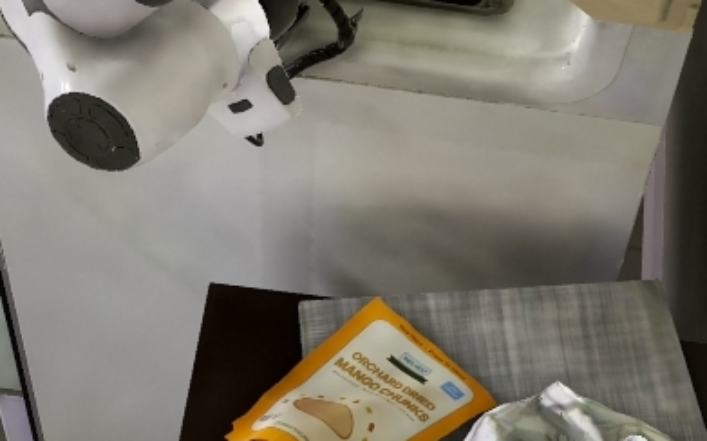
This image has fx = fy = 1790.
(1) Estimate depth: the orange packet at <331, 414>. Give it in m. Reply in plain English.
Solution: Roughly 1.42 metres.
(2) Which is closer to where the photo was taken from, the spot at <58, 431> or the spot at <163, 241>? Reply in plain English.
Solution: Closer: the spot at <163, 241>
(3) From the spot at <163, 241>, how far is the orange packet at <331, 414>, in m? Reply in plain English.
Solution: Around 0.38 metres, point to point.
